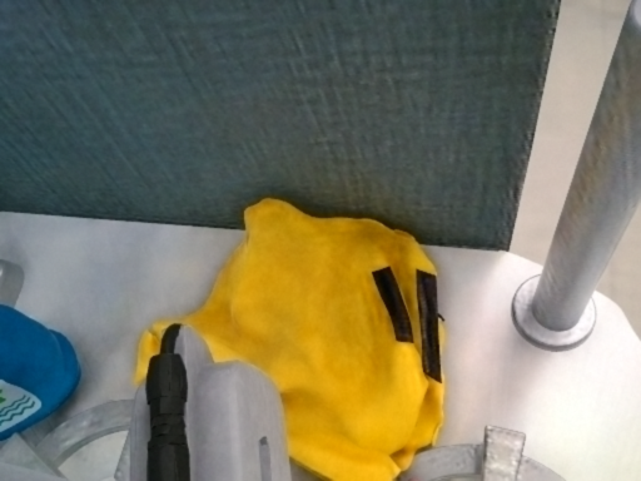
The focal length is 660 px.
Does the camera see pixel column 157, row 357 from a shorter distance than pixel column 92, row 137? Reply YES or NO.

YES

Which is at less depth: pixel column 399, row 366 or pixel column 274, row 418?

pixel column 274, row 418

how far away is pixel column 447, row 88 from the camera in this shot
(Unit: centimeters)

25.9 cm

